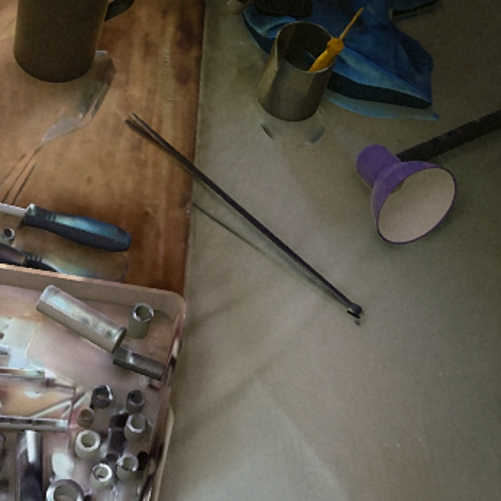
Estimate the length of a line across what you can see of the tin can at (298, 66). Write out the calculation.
Real span ≈ 12.3 cm
Opposite edges: (279, 119), (315, 23)
Apparent span = sqrt((315 - 279)^2 + (119 - 23)^2) = 103 px
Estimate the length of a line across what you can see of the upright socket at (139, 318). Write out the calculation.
Real span ≈ 4.2 cm
Opposite edges: (135, 338), (144, 302)
Apparent span = sqrt((144 - 135)^2 + (338 - 302)^2) = 37 px
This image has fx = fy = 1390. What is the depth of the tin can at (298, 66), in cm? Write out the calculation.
Depth = focal length * real span / apparent span = 1390 * 12.3 / 103 = 166.0 cm
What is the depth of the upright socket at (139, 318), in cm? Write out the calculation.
Depth = focal length * real span / apparent span = 1390 * 4.2 / 37 = 157.8 cm
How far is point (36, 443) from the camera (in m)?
1.398
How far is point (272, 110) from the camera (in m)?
1.715
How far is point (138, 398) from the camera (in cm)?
145.9
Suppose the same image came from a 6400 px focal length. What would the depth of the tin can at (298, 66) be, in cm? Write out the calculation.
Depth = focal length * real span / apparent span = 6400 * 12.3 / 103 = 764.3 cm
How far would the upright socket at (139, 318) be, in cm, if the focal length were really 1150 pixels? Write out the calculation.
Depth = focal length * real span / apparent span = 1150 * 4.2 / 37 = 130.5 cm
